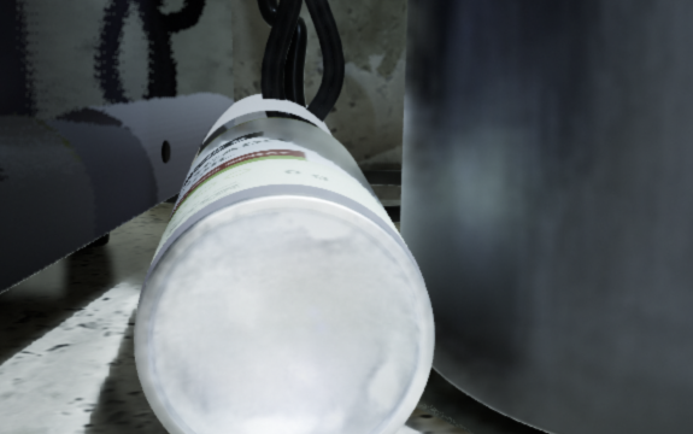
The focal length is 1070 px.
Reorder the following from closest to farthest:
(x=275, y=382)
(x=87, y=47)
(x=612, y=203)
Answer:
(x=612, y=203) → (x=275, y=382) → (x=87, y=47)

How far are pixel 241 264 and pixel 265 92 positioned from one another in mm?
191

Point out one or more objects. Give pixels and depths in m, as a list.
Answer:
- white cylindrical container [303,310]: 0.194 m

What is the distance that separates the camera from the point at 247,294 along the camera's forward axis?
192mm

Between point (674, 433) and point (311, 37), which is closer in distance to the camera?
point (674, 433)

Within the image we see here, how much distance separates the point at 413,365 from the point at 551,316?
0.085 ft

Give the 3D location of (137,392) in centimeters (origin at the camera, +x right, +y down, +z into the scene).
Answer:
(-4.7, 4.0, 24.2)

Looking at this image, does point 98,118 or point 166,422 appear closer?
point 166,422

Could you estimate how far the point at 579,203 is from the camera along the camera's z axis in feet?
0.59

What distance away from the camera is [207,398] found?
0.19m

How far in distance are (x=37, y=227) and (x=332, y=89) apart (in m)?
0.15

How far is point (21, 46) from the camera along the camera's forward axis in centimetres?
23.4

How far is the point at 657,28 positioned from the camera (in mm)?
166

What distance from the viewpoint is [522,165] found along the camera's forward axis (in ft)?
0.61

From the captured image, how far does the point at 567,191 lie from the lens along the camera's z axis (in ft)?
0.59

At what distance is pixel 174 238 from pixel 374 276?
36mm

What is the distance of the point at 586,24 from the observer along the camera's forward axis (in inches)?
6.84

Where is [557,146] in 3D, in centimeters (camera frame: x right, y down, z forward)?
(3.5, -1.2, 18.1)
